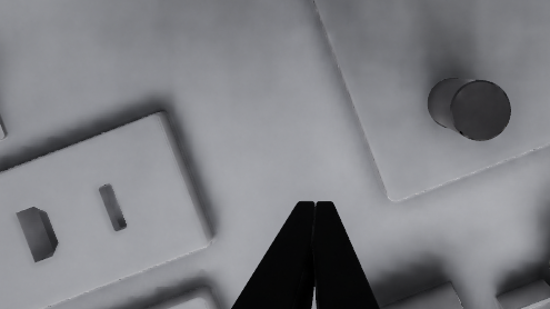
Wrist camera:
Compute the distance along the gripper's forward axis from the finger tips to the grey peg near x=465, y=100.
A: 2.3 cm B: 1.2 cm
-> A: 2.3 cm
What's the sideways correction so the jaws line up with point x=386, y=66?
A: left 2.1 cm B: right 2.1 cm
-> B: right 2.1 cm
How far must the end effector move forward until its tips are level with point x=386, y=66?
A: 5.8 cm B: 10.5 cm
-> A: 5.8 cm
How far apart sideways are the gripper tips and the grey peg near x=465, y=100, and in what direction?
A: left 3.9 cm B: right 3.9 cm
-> B: right 3.9 cm
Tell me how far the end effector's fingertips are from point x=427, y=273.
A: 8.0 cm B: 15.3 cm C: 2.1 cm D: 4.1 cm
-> A: 8.0 cm
